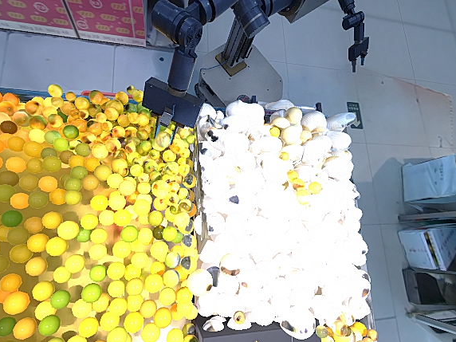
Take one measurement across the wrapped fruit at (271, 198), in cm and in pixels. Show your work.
Actual span ≈ 8.8 cm
Opposite edges: (271, 186), (271, 211)
Span in pixels = 211 - 186 = 25 px
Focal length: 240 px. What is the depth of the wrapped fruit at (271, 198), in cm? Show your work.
Distance = focal length × actual span / span in pixels = 240 × 8.8 / 25 = 84.5 cm
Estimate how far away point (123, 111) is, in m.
1.028
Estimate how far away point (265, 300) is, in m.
0.873
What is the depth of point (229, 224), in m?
0.855
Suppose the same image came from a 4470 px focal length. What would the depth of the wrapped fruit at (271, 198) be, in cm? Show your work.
Distance = focal length × actual span / span in pixels = 4470 × 8.8 / 25 = 1573.4 cm
